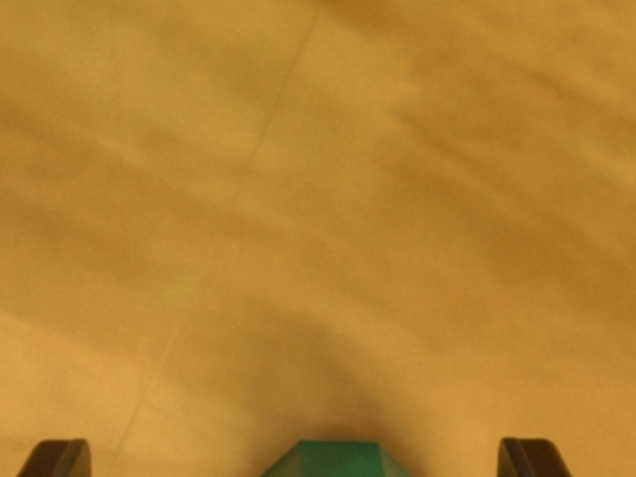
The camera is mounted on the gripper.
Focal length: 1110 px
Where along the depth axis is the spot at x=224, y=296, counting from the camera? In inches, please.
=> ~8.4 inches.
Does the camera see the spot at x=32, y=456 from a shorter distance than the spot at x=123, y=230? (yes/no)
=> Yes.
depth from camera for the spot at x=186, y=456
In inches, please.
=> ~8.7 inches.
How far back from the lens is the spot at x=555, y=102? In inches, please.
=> ~8.2 inches.
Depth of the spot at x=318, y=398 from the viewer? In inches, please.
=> ~8.6 inches.
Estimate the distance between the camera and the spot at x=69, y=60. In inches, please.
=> ~8.1 inches.
